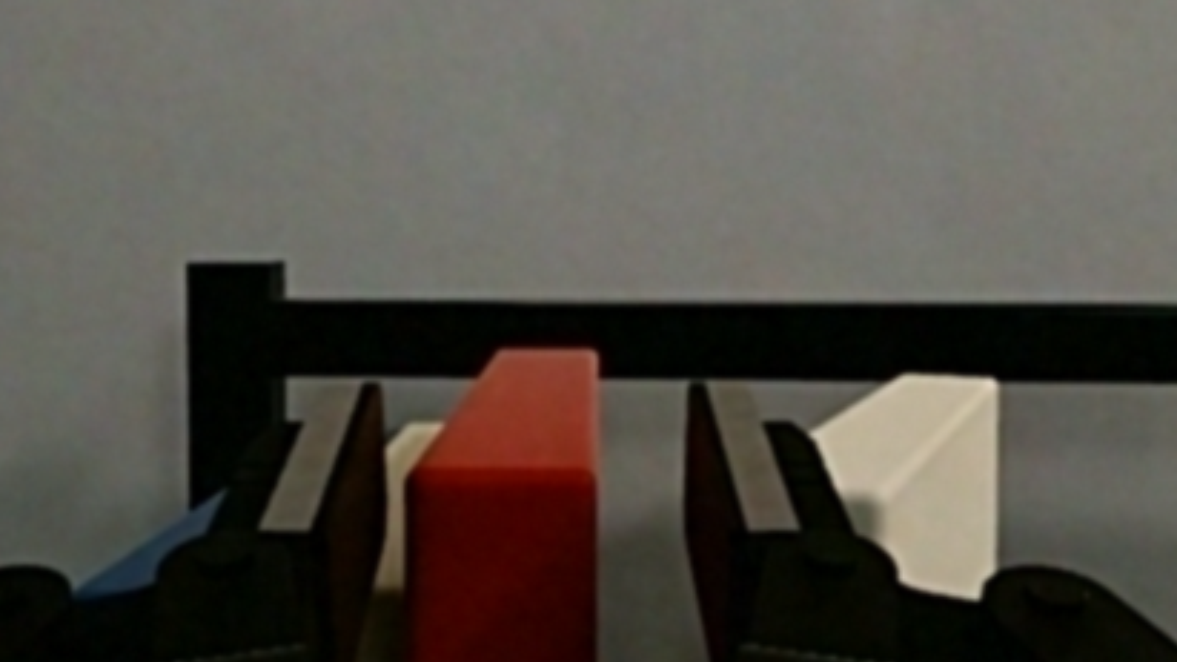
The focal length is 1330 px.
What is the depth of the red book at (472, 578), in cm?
15.8
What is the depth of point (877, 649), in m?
0.109
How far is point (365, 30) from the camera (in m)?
0.389
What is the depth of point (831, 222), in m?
0.382
